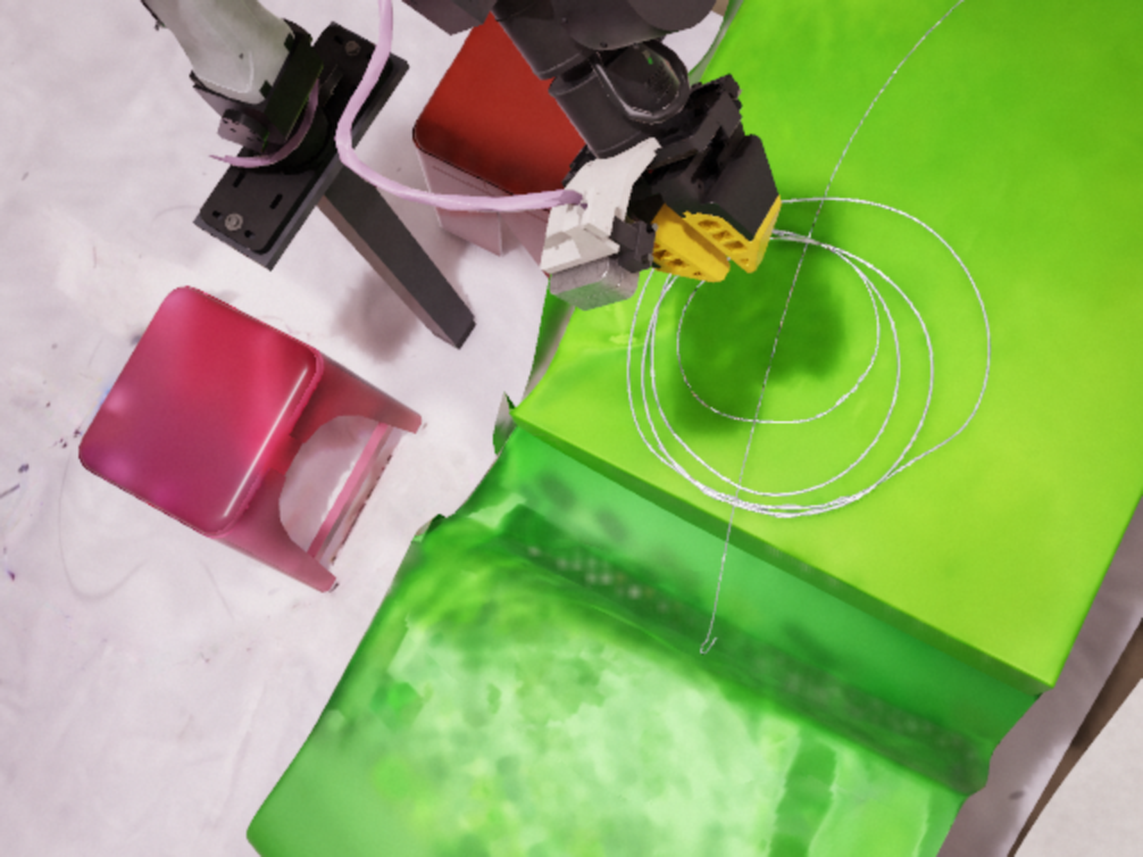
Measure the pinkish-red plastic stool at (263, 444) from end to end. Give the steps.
Real size ≈ 29.2 cm
Endpoints: (123, 367), (356, 495)
Size in the image = √((356 - 123)² + (495 - 367)²) = 266 px
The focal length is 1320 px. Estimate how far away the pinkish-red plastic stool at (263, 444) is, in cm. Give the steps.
Distance from the camera = focal length × real size / size in the image = 1320 × 29.2 / 266 = 144.9 cm
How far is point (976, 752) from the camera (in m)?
0.975
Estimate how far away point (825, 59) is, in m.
1.061
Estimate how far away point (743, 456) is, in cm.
99.7
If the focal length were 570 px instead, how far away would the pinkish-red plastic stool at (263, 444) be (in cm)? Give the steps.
Distance from the camera = focal length × real size / size in the image = 570 × 29.2 / 266 = 62.6 cm
